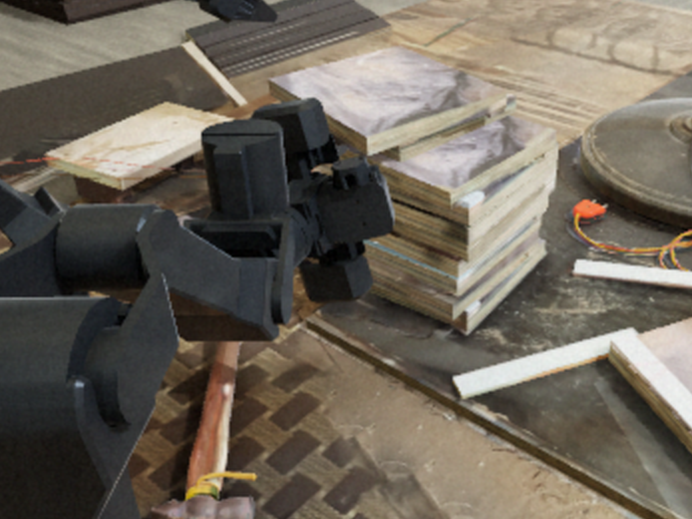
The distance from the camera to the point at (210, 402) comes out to 80.5 centimetres.
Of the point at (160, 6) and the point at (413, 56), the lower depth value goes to the point at (413, 56).
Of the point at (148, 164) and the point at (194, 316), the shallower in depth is the point at (194, 316).
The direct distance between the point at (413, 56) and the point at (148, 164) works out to 42.1 centimetres.
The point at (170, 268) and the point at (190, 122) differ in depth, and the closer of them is the point at (170, 268).
